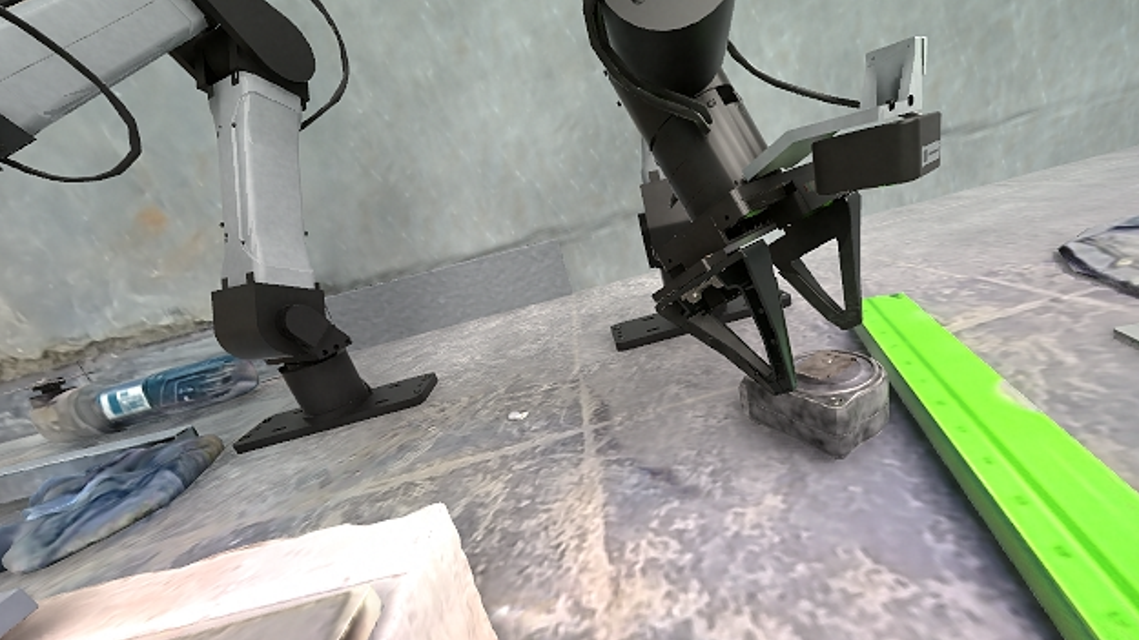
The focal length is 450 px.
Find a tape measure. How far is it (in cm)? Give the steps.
Position in the image: (841, 381)
Edges: (796, 440), (837, 350)
Size in the image = √((837 - 796)² + (440 - 350)²) = 99 px
Physical size ≈ 6.1 cm
Distance from the camera = focal length × physical size / size in the image = 450 × 6.1 / 99 = 27.7 cm
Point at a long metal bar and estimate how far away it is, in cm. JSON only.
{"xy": [10, 482], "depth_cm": 44.7}
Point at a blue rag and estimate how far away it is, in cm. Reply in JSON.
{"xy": [97, 513], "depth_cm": 36.9}
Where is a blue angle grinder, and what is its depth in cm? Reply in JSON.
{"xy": [184, 383], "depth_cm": 62.4}
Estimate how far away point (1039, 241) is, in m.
0.496
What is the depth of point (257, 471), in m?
0.416
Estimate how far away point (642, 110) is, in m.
0.250
